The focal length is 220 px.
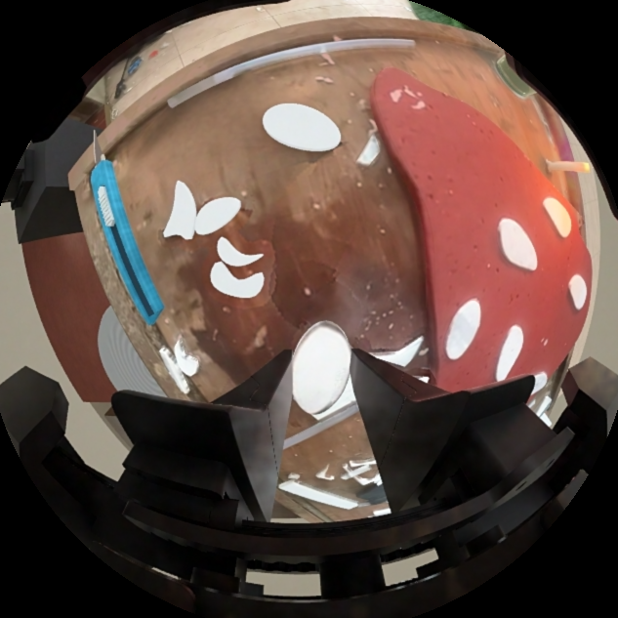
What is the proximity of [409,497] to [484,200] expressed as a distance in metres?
0.167

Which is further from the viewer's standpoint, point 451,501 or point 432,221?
point 432,221

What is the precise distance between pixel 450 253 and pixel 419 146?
2.76 inches

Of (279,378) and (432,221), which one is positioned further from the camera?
(432,221)

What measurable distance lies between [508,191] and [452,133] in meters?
0.060

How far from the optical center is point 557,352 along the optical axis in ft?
0.479

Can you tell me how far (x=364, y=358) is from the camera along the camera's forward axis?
8.8cm

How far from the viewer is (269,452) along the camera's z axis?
0.054 metres

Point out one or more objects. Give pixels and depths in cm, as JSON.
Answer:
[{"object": "blue utility knife", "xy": [107, 193], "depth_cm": 10.3}, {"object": "long white bar", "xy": [336, 500], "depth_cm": 24.2}, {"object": "red mushroom cap", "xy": [496, 229], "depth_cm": 11.2}]

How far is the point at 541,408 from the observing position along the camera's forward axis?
19.5cm

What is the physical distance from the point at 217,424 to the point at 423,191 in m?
0.144

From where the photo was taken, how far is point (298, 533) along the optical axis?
0.028 meters

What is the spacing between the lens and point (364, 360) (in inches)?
3.38

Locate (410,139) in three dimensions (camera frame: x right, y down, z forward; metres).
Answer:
(0.061, -0.102, 0.097)

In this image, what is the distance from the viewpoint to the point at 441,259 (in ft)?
0.402

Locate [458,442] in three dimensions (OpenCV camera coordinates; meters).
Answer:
(0.033, 0.030, 0.036)

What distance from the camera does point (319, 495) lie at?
234 millimetres

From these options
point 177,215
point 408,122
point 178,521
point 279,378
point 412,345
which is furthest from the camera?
point 412,345
